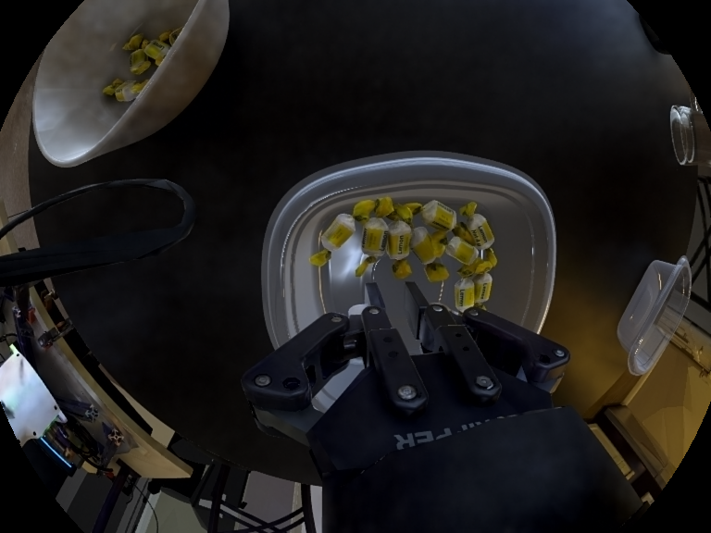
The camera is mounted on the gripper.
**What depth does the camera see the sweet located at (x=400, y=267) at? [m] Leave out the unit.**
0.169

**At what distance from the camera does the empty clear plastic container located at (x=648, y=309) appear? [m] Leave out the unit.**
0.175

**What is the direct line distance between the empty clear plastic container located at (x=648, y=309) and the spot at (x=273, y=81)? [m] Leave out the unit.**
0.456

